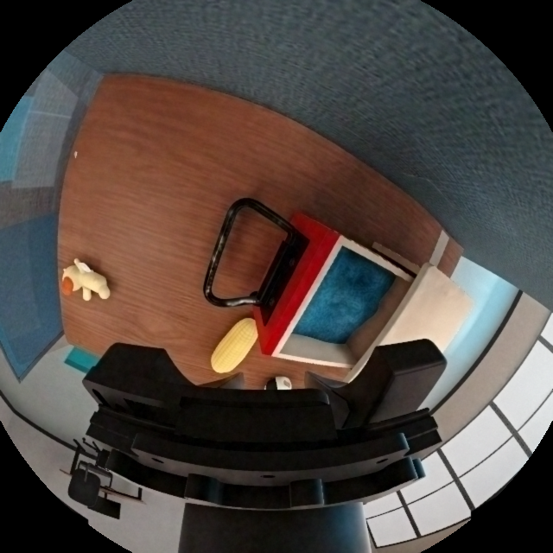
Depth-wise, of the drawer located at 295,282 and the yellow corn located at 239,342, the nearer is the drawer.
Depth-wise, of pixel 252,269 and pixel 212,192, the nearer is pixel 212,192.
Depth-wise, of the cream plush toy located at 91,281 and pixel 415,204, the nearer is the cream plush toy located at 91,281.
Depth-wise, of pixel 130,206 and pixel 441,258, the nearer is pixel 130,206.
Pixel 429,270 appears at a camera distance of 6.0 inches.
